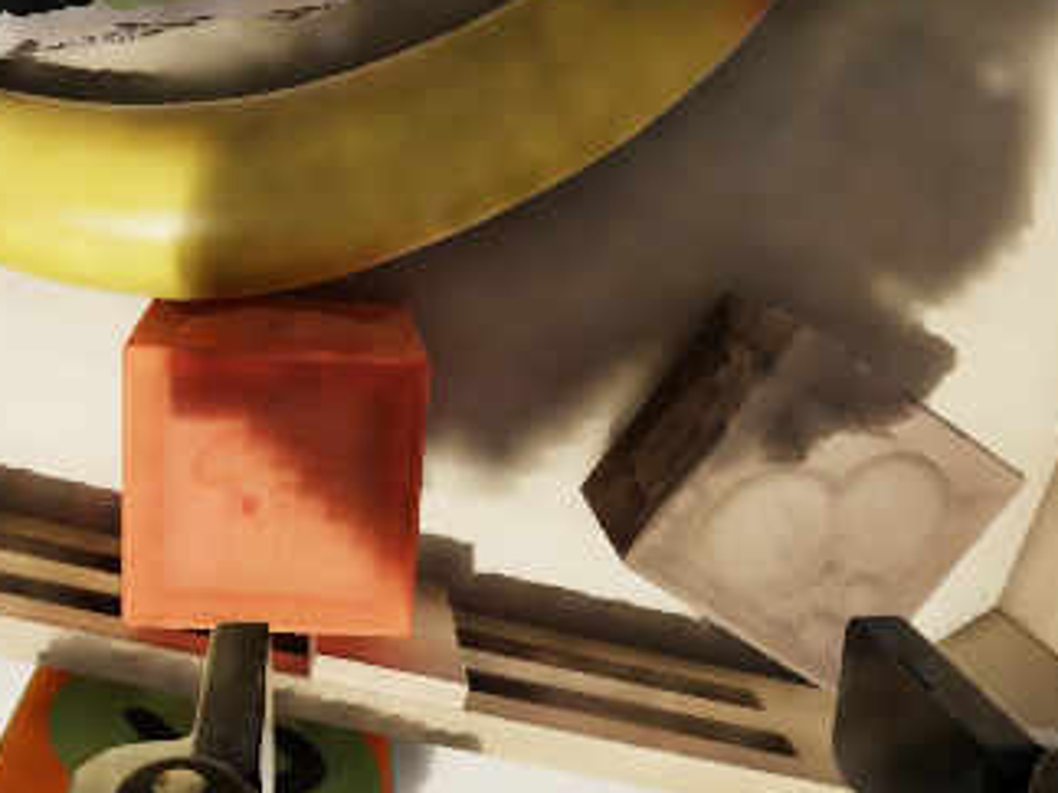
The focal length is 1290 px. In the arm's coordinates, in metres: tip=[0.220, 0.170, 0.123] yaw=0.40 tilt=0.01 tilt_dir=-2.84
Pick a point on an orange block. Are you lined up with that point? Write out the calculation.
Orange block: pixel (244, 440)
Going straight down, the gripper lands at: (457, 433)
Error right in the image ≈ -0.044 m
Error up in the image ≈ 0.013 m
Image right, in the arm's axes = (cos(yaw), sin(yaw)) = (cos(0.40), sin(0.40)) = (0.921, 0.389)
Image up, in the arm's axes = (-sin(yaw), cos(yaw)) = (-0.389, 0.921)
Move = error right × image right + error up × image up = -0.044 × (0.921, 0.389) + 0.013 × (-0.389, 0.921) = (-0.046, -0.005) m
New position = tip + move = (0.220, 0.170) + (-0.046, -0.005) = (0.174, 0.165) m
Distance to move = √((-0.046)² + (-0.005)²) = 0.046 m
Lined up (within 0.02 m)? 0.046 ≥ 0.02, so no
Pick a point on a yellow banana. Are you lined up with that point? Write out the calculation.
Yellow banana: pixel (427, 162)
Going straight down, the gripper lands at: (457, 433)
Error right in the image ≈ -0.011 m
Error up in the image ≈ 0.061 m
Image right, in the arm's axes = (cos(yaw), sin(yaw)) = (cos(0.40), sin(0.40)) = (0.921, 0.389)
Image up, in the arm's axes = (-sin(yaw), cos(yaw)) = (-0.389, 0.921)
Move = error right × image right + error up × image up = -0.011 × (0.921, 0.389) + 0.061 × (-0.389, 0.921) = (-0.034, 0.052) m
New position = tip + move = (0.220, 0.170) + (-0.034, 0.052) = (0.186, 0.222) m
Distance to move = √((-0.034)² + 0.052²) = 0.062 m
Lined up (within 0.02 m)? 0.062 ≥ 0.02, so no
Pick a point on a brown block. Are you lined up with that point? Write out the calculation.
Brown block: pixel (830, 493)
Going straight down, the gripper lands at: (457, 433)
Error right in the image ≈ 0.063 m
Error up in the image ≈ 0.003 m
Image right, in the arm's axes = (cos(yaw), sin(yaw)) = (cos(0.40), sin(0.40)) = (0.921, 0.389)
Image up, in the arm's axes = (-sin(yaw), cos(yaw)) = (-0.389, 0.921)
Move = error right × image right + error up × image up = 0.063 × (0.921, 0.389) + 0.003 × (-0.389, 0.921) = (0.057, 0.027) m
New position = tip + move = (0.220, 0.170) + (0.057, 0.027) = (0.277, 0.197) m
Distance to move = √(0.057² + 0.027²) = 0.063 m
Lined up (within 0.02 m)? 0.063 ≥ 0.02, so no
